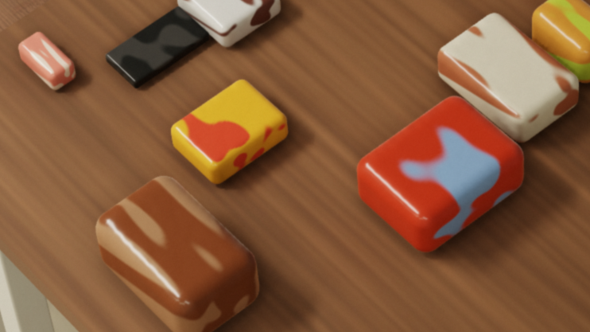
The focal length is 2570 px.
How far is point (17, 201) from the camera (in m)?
2.409
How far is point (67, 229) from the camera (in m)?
2.383
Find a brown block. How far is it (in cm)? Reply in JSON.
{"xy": [169, 244], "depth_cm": 227.4}
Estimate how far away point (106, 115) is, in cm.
246.1
